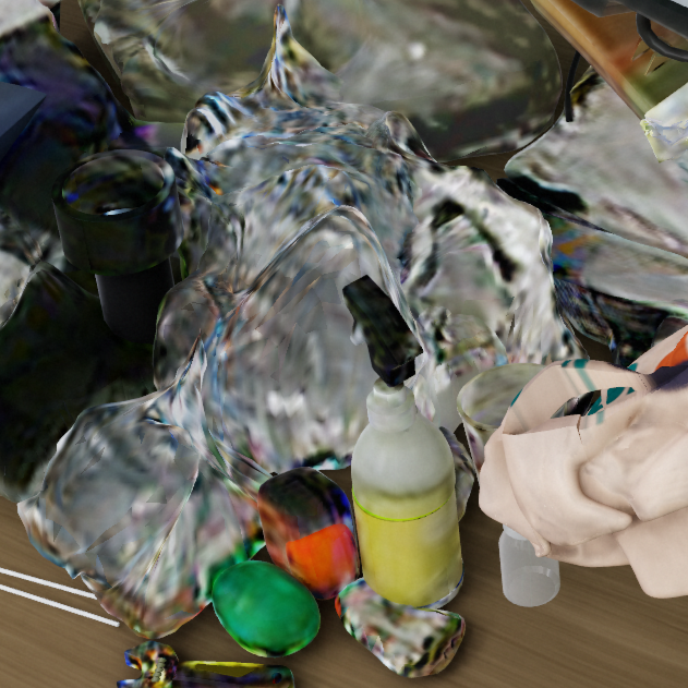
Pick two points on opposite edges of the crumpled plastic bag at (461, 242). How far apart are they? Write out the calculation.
Real size ≈ 10.8 cm
Opposite edges: (402, 261), (544, 218)
Size in the image = √((544 − 402)² + (261 − 218)²) = 148 px
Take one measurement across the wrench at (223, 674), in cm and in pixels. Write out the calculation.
Real size ≈ 10.1 cm
Opposite edges: (141, 673), (293, 676)
Size in the image = √((293 − 141)² + (676 − 673)²) = 152 px
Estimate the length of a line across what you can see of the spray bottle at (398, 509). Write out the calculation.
Real size ≈ 6.7 cm
Opposite edges: (355, 513), (456, 504)
Size in the image = √((456 − 355)² + (513 − 504)²) = 101 px
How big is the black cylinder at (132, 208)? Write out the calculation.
Real size ≈ 8.7 cm
Opposite edges: (57, 224), (178, 200)
Size in the image = √((178 − 57)² + (224 − 200)²) = 123 px
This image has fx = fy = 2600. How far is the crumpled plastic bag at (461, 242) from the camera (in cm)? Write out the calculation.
Depth = focal length × real size / size in the image = 2600 × 10.8 / 148 = 189.7 cm
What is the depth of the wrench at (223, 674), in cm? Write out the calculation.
Depth = focal length × real size / size in the image = 2600 × 10.1 / 152 = 172.8 cm
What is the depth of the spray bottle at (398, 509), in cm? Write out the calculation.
Depth = focal length × real size / size in the image = 2600 × 6.7 / 101 = 172.5 cm
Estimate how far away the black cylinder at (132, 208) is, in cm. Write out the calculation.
Depth = focal length × real size / size in the image = 2600 × 8.7 / 123 = 183.9 cm
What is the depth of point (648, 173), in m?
2.03
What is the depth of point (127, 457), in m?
1.70
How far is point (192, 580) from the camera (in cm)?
172.2
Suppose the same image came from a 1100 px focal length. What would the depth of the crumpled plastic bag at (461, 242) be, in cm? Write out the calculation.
Depth = focal length × real size / size in the image = 1100 × 10.8 / 148 = 80.3 cm
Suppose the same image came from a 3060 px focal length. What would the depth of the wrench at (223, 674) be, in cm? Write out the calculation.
Depth = focal length × real size / size in the image = 3060 × 10.1 / 152 = 203.3 cm
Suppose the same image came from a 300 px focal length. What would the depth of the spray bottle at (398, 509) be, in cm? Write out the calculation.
Depth = focal length × real size / size in the image = 300 × 6.7 / 101 = 19.9 cm
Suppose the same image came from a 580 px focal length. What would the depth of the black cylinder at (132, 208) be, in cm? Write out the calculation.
Depth = focal length × real size / size in the image = 580 × 8.7 / 123 = 41.0 cm
